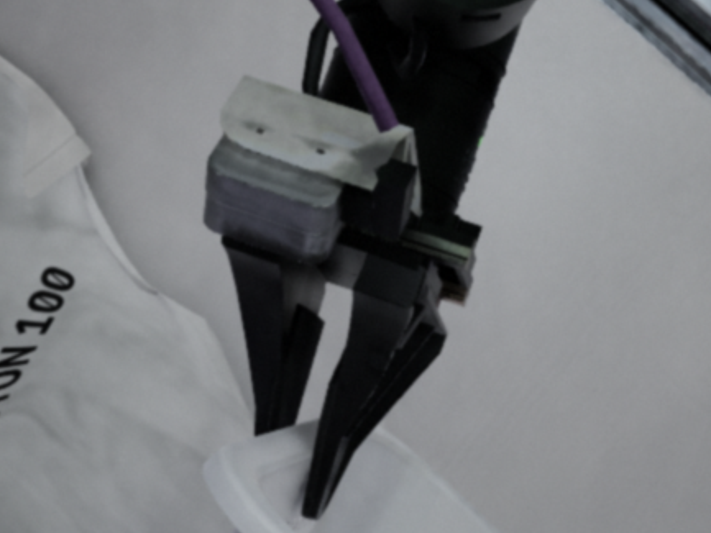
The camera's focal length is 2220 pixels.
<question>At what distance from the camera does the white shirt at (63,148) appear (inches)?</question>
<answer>Estimated at 45.4 in.</answer>
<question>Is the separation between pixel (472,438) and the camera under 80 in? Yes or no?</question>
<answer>yes</answer>
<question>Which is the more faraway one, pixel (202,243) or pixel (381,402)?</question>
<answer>It's pixel (202,243).</answer>
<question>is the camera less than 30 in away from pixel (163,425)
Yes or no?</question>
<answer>no</answer>
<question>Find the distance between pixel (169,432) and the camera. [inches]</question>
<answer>About 43.4 in from the camera.</answer>
